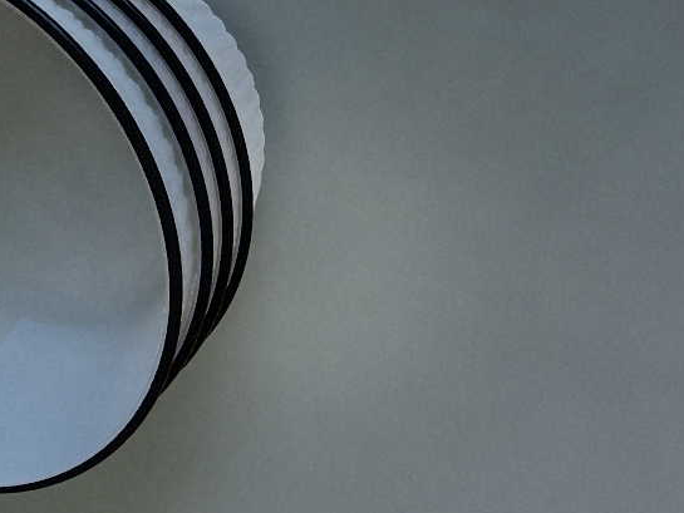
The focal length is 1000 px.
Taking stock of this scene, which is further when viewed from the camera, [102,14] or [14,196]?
[14,196]

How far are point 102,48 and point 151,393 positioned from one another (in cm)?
6.4

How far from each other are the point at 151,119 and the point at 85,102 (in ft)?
0.174

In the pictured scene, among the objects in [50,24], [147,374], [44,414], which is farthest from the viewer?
[44,414]

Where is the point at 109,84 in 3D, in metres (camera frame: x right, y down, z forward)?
(-0.039, -0.028, 0.163)

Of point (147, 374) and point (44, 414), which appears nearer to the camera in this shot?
point (147, 374)

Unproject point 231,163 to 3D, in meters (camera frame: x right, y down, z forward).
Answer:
(-0.023, -0.019, 0.206)

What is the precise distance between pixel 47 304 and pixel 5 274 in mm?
13

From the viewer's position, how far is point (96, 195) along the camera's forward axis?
231mm

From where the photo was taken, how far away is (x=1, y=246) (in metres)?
0.245

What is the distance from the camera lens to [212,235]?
0.188m

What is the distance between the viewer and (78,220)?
9.26 inches

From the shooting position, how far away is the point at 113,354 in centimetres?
22.5

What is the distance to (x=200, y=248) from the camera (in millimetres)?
189

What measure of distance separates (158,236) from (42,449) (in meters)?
0.055

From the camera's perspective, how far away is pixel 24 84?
225 millimetres

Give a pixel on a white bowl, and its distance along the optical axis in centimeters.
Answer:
(236, 82), 22.4 centimeters

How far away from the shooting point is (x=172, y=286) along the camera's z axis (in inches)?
6.86
